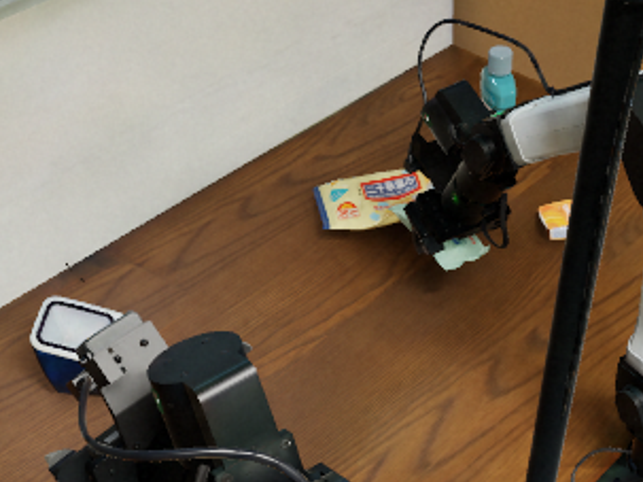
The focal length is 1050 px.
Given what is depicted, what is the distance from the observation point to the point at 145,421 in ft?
2.19

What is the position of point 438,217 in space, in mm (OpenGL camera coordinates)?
(136, 27, -1225)

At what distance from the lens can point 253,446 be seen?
0.57 meters

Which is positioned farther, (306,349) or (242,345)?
(306,349)

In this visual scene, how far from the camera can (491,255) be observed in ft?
4.63

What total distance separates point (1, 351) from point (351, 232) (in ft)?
1.60

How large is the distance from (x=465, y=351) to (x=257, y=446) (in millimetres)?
735

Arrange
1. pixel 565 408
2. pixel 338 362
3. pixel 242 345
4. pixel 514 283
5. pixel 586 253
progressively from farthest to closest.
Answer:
pixel 514 283
pixel 338 362
pixel 565 408
pixel 586 253
pixel 242 345

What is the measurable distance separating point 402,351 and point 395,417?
105mm

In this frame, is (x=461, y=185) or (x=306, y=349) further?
(x=306, y=349)

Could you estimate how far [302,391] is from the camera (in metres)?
1.25

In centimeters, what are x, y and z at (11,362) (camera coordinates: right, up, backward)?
(-38.4, -15.0, -131.0)

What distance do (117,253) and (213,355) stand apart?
0.90m

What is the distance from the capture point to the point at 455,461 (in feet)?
3.79

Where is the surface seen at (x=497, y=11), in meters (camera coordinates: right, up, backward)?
(0.288, 0.375, -1.724)

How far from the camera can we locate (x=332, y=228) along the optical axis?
141.8 centimetres

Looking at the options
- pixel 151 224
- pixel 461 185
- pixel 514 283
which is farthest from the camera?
pixel 151 224

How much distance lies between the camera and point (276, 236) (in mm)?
1466

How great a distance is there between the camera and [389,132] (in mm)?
1644

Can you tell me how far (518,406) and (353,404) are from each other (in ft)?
0.63

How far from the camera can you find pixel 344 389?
1.24 m

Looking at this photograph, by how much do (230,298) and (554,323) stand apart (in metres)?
0.73
